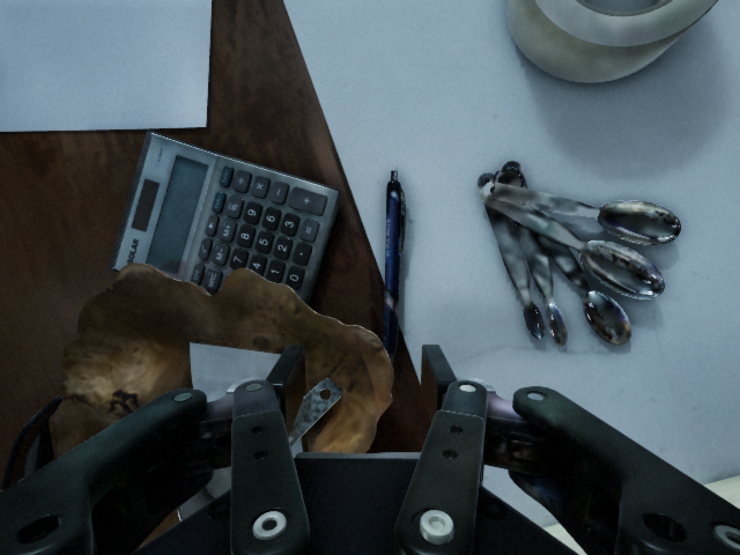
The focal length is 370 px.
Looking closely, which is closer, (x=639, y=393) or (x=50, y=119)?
(x=639, y=393)

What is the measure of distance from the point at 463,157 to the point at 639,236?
0.409ft

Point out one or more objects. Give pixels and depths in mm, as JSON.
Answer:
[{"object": "silver measuring spoons", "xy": [548, 235], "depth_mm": 237}, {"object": "blue pen", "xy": [392, 289], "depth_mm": 249}]

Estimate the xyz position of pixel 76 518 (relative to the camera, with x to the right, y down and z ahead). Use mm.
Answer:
(-50, 41, 63)

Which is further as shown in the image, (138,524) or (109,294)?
(109,294)

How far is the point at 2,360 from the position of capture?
0.298 m

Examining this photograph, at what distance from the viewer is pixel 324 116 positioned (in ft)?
0.872

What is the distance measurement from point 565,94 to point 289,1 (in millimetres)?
207

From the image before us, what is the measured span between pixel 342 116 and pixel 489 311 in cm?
17.3

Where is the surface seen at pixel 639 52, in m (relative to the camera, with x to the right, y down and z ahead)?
(0.155, -0.129, 0.211)

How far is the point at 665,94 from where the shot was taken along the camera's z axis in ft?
0.782

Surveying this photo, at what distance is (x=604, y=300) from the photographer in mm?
236

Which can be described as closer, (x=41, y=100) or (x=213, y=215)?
(x=213, y=215)

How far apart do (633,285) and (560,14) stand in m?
0.169

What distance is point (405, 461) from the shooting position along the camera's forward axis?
0.080 meters

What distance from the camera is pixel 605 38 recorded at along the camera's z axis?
206mm

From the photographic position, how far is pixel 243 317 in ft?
0.748

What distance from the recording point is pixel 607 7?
24.3 centimetres
